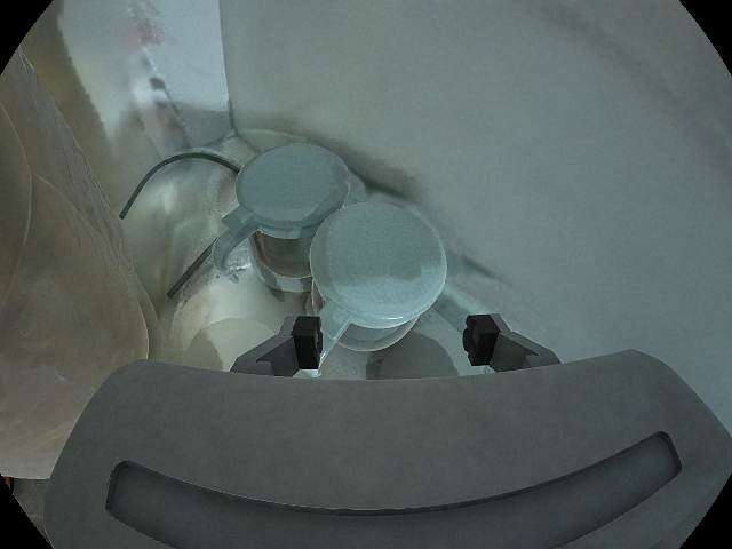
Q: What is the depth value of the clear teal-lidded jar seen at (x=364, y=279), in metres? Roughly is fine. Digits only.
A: 0.16
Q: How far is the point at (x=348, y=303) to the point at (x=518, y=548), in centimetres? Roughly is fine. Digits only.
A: 13
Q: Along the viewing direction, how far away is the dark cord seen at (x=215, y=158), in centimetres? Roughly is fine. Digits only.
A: 30
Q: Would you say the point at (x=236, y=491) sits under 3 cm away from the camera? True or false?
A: False
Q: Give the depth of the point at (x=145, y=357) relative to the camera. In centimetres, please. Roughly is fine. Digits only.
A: 19
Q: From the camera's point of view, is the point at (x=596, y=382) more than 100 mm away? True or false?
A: False
